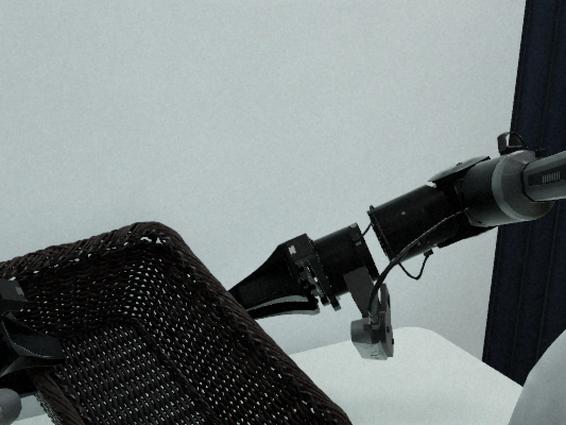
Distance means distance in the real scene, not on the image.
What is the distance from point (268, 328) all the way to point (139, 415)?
10.72 inches

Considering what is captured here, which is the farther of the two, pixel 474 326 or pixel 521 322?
pixel 521 322

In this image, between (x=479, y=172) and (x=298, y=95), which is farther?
(x=298, y=95)

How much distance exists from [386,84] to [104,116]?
34.5 cm

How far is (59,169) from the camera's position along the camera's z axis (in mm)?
736

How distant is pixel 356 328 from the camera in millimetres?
647

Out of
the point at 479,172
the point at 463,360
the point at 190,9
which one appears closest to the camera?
the point at 479,172

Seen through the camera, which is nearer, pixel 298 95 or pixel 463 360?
pixel 298 95

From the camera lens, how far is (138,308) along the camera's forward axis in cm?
74.6

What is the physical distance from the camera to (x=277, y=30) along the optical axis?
2.677ft

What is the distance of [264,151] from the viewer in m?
0.848

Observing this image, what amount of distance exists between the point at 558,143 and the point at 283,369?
131.7 centimetres

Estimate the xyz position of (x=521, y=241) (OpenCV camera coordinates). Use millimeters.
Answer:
(598, 73, 1893)

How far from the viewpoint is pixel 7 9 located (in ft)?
2.215

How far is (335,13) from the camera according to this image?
33.33 inches

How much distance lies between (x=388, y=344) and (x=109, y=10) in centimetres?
40.3

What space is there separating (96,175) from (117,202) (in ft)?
0.119

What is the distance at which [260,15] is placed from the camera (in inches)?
31.54

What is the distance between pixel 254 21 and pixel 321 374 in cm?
40.3

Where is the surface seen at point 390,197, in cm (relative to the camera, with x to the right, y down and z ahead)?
(13.6, -1.9, 95.9)

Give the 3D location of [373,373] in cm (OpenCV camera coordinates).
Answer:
(10.5, 18.8, 88.5)

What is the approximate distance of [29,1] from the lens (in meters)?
0.682

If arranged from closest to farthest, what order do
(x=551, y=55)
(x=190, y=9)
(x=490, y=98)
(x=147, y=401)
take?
(x=147, y=401), (x=190, y=9), (x=490, y=98), (x=551, y=55)
